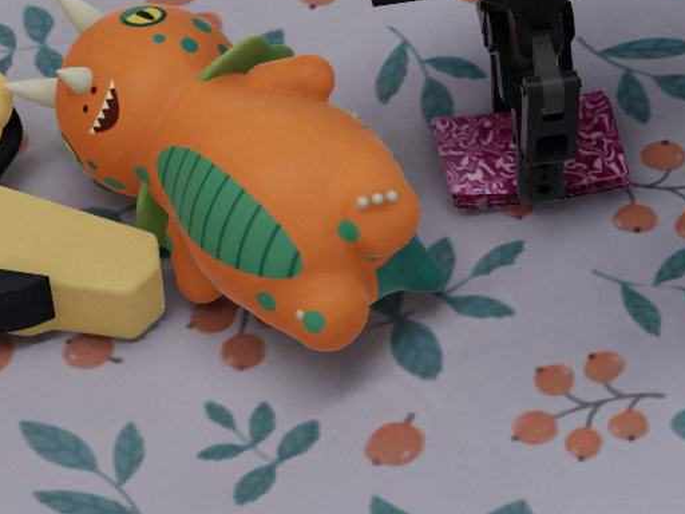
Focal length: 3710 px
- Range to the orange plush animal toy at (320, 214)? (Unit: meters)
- About 1.67 m from the camera.
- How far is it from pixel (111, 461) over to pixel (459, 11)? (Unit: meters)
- That's roughly 0.33 m.
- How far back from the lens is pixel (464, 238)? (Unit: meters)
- That's 1.77 m.
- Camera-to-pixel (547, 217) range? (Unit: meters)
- Estimated at 1.78 m.
